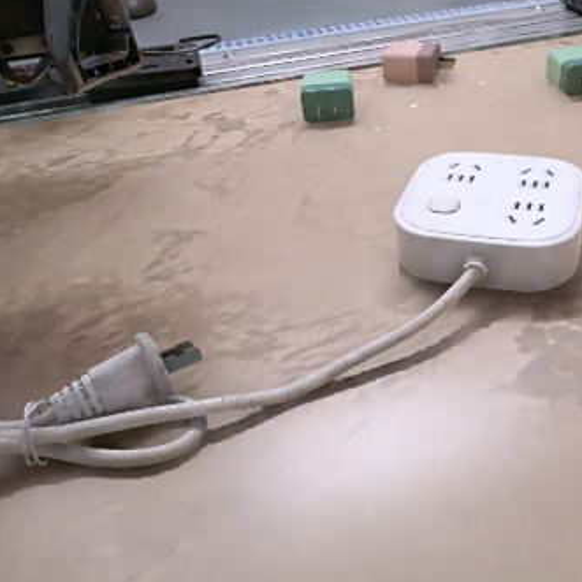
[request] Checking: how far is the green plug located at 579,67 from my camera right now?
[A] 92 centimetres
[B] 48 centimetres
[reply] [B] 48 centimetres
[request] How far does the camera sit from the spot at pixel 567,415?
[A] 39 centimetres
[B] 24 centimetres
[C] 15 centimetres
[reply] [B] 24 centimetres
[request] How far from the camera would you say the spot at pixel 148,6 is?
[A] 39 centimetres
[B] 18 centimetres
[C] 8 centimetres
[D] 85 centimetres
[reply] [D] 85 centimetres
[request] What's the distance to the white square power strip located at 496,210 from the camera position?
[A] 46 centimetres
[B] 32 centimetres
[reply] [B] 32 centimetres
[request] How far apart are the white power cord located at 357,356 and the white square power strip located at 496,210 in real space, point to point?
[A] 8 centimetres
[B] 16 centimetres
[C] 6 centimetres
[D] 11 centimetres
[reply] [D] 11 centimetres
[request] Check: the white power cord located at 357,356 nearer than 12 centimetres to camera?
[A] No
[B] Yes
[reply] [A] No
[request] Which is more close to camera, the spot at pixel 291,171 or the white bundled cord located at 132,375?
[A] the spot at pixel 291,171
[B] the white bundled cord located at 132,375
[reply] [B] the white bundled cord located at 132,375
